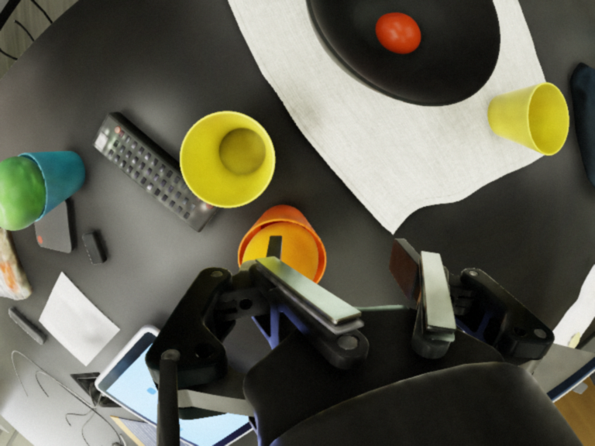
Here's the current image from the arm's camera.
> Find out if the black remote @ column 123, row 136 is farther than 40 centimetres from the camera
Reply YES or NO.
NO
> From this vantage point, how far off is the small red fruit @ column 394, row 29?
That's 19.9 centimetres.
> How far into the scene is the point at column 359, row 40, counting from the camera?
Its depth is about 23.1 centimetres.
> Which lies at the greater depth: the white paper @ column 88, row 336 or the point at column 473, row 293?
Looks like the white paper @ column 88, row 336.
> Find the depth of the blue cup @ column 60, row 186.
About 23.8 centimetres from the camera.
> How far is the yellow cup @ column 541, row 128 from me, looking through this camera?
I'd estimate 23.6 centimetres.
